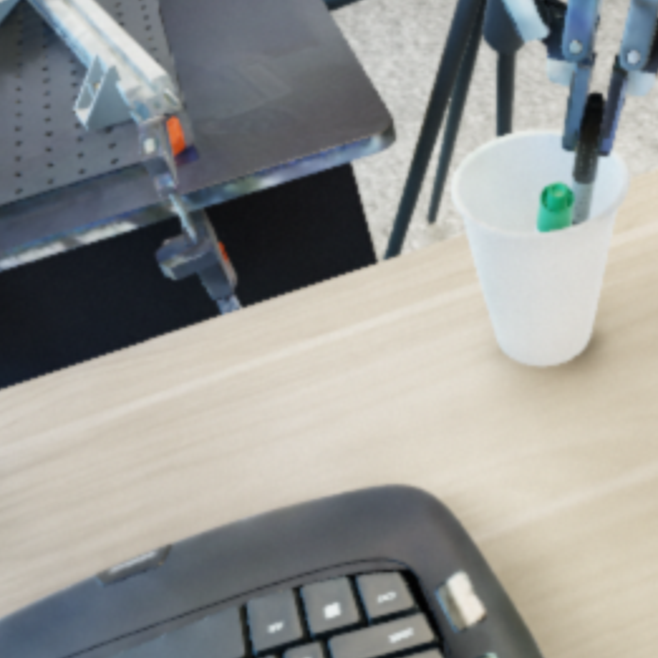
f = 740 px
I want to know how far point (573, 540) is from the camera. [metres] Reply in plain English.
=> Its depth is about 0.342m.
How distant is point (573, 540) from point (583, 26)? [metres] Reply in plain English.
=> Around 0.228m.
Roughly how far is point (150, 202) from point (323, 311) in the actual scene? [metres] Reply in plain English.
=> 0.200m or so.
